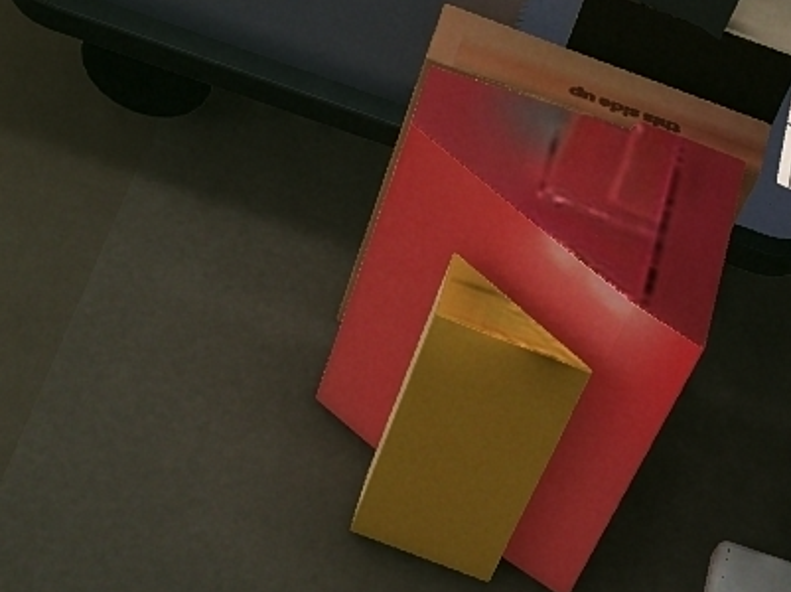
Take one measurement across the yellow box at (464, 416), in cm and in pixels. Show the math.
Real span: about 12.5 cm
Opposite edges: (400, 391), (554, 451)
Apparent span = sqrt((554 - 400)^2 + (451 - 391)^2) = 165 px
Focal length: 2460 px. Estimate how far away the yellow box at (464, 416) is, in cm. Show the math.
Depth = focal length * real span / apparent span = 2460 * 12.5 / 165 = 186.4 cm
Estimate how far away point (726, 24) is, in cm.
189.9
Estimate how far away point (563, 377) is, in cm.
181.1
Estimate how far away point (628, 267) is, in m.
1.788
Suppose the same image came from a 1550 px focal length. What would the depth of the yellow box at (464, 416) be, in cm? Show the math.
Depth = focal length * real span / apparent span = 1550 * 12.5 / 165 = 117.4 cm
